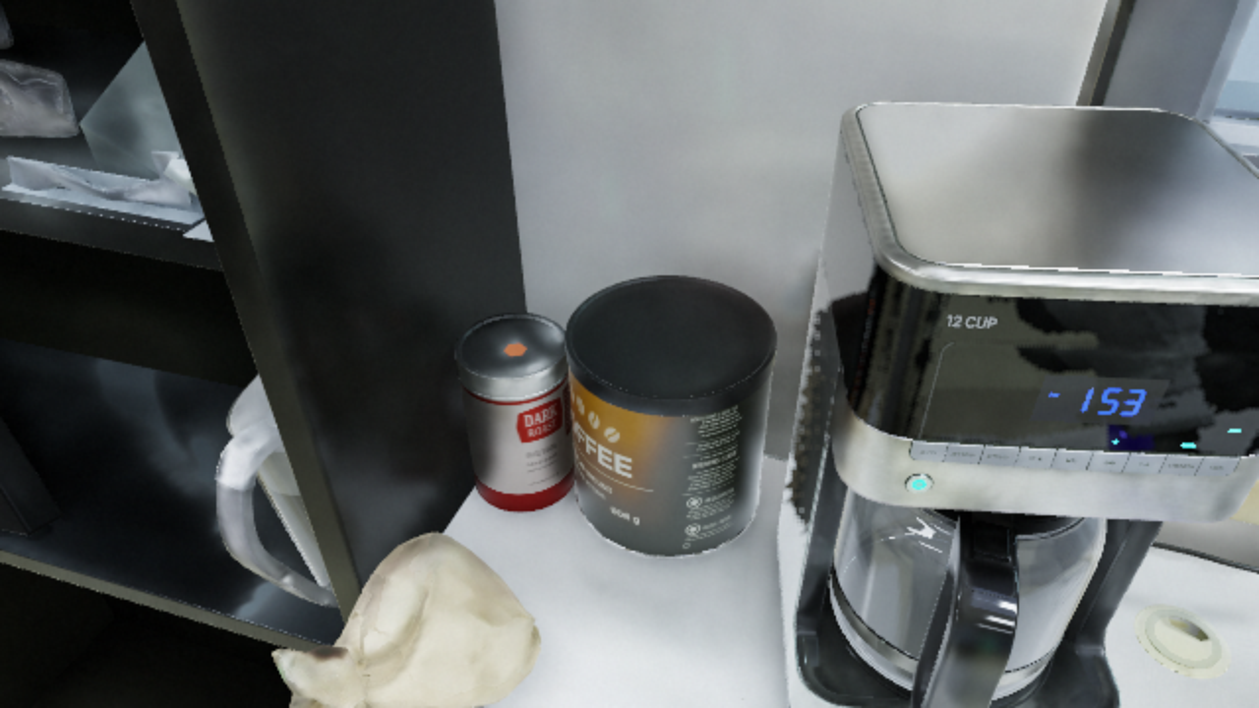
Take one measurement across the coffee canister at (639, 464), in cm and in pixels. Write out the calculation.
Real size ≈ 14.7 cm
Opposite edges: (574, 463), (760, 466)
Apparent size = √((760 − 574)² + (466 − 463)²) = 186 px
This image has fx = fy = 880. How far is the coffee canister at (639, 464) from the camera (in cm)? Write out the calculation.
Distance from the camera = focal length × real size / apparent size = 880 × 14.7 / 186 = 69.5 cm
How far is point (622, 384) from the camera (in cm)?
61.6
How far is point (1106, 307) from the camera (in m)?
0.361
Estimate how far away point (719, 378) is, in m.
0.620
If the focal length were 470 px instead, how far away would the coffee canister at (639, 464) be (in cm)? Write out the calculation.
Distance from the camera = focal length × real size / apparent size = 470 × 14.7 / 186 = 37.1 cm
